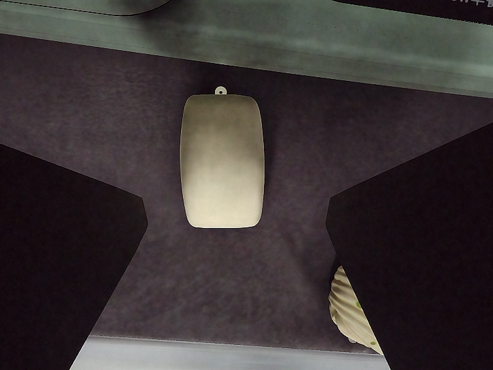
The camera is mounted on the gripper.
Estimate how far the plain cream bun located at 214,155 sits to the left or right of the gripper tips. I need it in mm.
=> left: 9 mm
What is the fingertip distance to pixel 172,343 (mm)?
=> 114 mm
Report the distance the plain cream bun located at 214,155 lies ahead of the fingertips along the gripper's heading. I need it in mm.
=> 24 mm
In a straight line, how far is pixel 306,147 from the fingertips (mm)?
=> 77 mm
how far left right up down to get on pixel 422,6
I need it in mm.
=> right: 64 mm / up: 59 mm
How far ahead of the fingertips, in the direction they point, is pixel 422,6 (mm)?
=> 39 mm
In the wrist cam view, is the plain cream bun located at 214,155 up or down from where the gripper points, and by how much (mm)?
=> up: 9 mm
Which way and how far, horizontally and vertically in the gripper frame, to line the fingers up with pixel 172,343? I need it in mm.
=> left: 40 mm / down: 105 mm
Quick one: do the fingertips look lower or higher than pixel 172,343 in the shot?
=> higher
